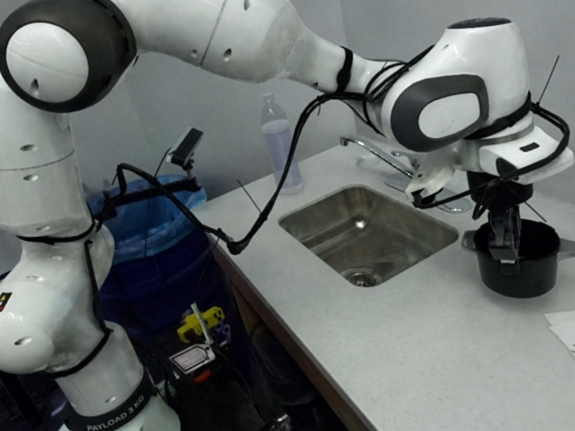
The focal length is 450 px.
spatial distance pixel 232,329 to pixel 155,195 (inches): 27.4
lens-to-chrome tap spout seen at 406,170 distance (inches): 43.0
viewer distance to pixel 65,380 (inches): 23.7
